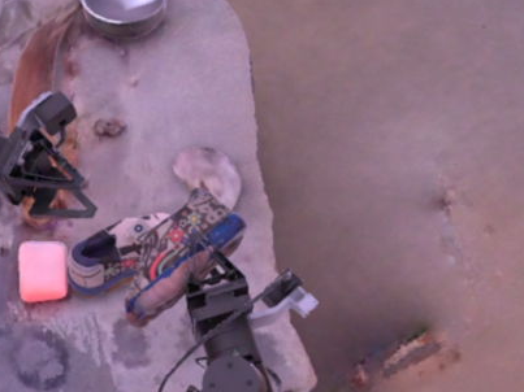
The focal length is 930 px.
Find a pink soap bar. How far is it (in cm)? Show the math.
Position in the image: (34, 278)
Endpoints: (44, 241), (44, 299)
Size in the image = 299 - 241 = 58 px
True size ≈ 8.1 cm
Depth = focal length * true size / size in the image = 930 * 8.1 / 58 = 129.9 cm
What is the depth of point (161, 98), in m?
1.422
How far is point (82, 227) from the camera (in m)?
1.302
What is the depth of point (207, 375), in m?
0.921
